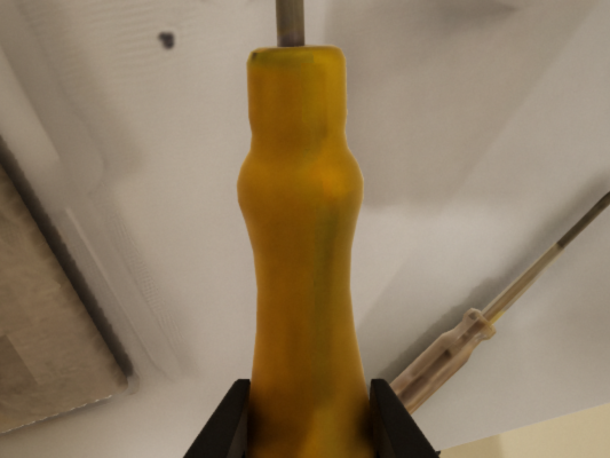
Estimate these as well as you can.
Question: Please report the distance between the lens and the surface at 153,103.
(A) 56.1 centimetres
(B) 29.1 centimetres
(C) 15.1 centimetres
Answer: (C)

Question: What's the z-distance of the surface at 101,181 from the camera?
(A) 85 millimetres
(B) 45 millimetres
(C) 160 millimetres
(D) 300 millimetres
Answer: (C)

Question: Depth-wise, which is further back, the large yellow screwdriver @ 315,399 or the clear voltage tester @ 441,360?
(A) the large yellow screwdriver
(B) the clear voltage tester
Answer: (B)

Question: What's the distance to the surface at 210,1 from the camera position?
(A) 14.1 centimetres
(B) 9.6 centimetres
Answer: (A)

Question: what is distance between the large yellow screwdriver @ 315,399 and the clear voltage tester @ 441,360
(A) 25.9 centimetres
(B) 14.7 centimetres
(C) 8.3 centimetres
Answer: (C)

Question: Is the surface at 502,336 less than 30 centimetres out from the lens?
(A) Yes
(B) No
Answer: (A)

